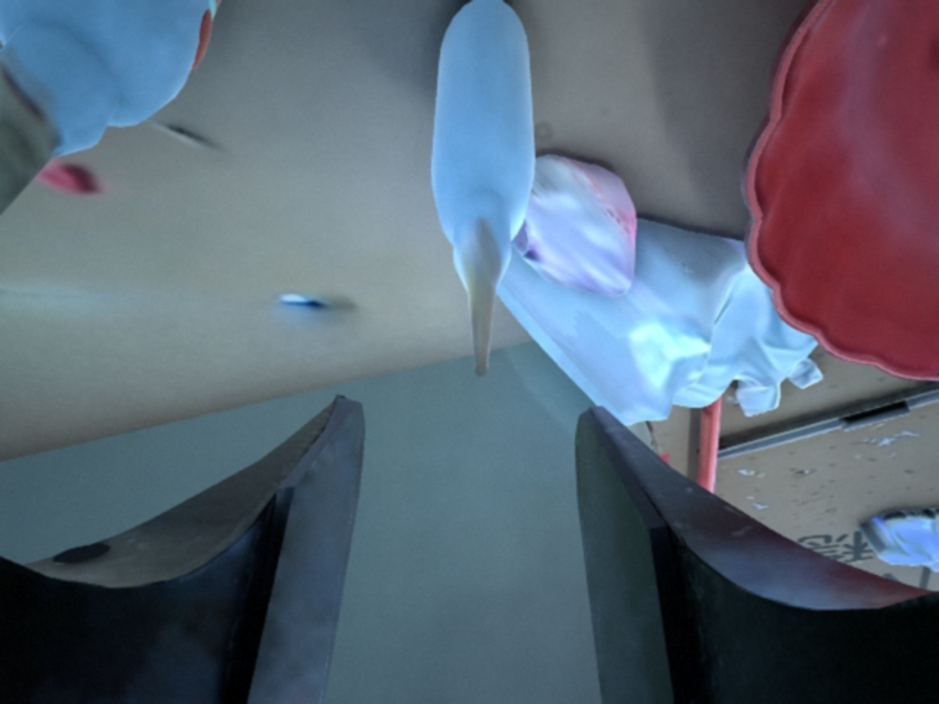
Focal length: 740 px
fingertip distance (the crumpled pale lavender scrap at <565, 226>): 11.3 centimetres
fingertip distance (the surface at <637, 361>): 12.4 centimetres
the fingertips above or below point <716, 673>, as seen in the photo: above
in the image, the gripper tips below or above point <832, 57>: below
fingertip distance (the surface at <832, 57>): 13.0 centimetres
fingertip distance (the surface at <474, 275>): 2.7 centimetres
